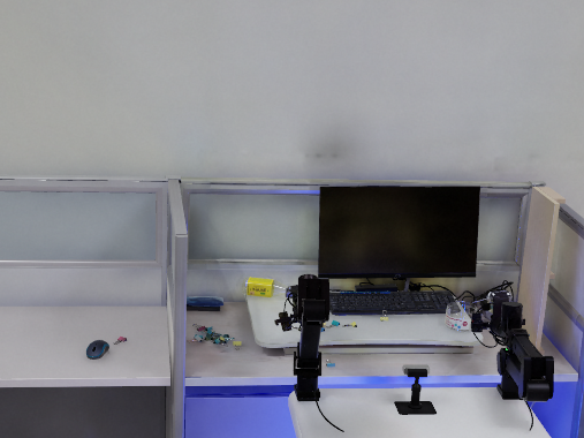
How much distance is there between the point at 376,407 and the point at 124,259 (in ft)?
3.735

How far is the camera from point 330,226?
13.250 feet

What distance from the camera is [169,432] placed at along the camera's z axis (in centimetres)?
386.3

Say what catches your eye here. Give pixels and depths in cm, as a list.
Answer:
- black monitor (392, 217): 404.7 cm
- round transparent plastic container (463, 316): 385.0 cm
- black keyboard (381, 301): 402.9 cm
- clear bottle (252, 285): 408.0 cm

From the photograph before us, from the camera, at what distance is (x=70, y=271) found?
4074 mm

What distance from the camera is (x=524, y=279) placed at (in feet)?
12.754

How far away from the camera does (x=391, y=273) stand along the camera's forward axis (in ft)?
13.435

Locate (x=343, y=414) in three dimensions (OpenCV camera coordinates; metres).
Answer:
(0.145, 0.547, 3.350)

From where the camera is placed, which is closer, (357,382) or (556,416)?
(357,382)

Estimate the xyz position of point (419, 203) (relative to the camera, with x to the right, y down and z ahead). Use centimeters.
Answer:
(43.1, -5.2, 404.2)

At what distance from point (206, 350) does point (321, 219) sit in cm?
61.5

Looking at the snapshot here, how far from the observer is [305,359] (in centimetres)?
339.2

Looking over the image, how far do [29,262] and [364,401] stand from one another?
131.2 centimetres

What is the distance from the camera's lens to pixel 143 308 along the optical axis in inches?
162.17

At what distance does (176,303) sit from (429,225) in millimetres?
1011

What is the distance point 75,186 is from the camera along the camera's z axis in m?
3.992

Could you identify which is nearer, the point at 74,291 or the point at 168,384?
the point at 168,384
